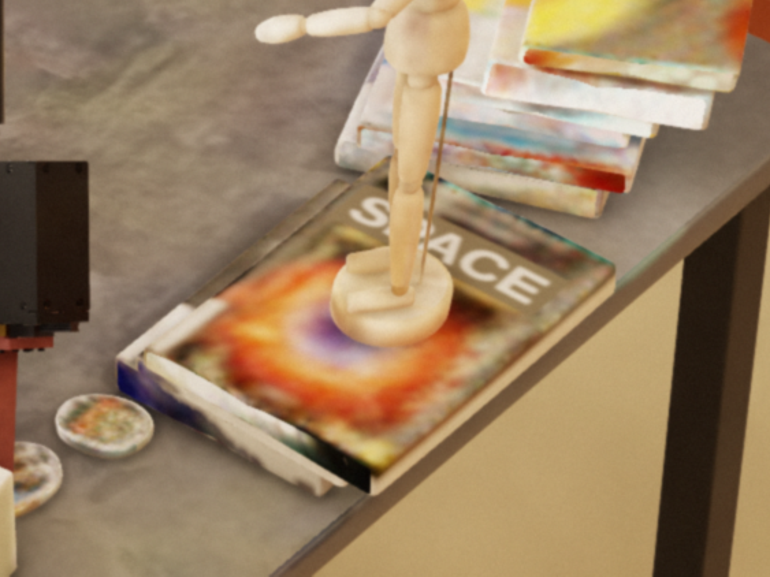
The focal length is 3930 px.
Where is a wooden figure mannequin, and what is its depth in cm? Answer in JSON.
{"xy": [365, 293], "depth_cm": 220.2}
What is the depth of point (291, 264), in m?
2.268
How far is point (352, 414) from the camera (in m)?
2.165
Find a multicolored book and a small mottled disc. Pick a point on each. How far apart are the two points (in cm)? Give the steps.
Multicolored book: at (465, 142), depth ~ 236.9 cm
Small mottled disc: at (100, 435), depth ~ 221.9 cm
Difference across the image ~ 27.5 cm
Depth difference = 236.9 - 221.9 = 15.0 cm
Total distance = sqrt(difference across the image**2 + depth difference**2) = sqrt(27.5**2 + 15.0**2) = 31.3 cm
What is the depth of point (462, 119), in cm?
238.5
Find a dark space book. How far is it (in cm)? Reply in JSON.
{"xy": [527, 285], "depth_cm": 225.1}
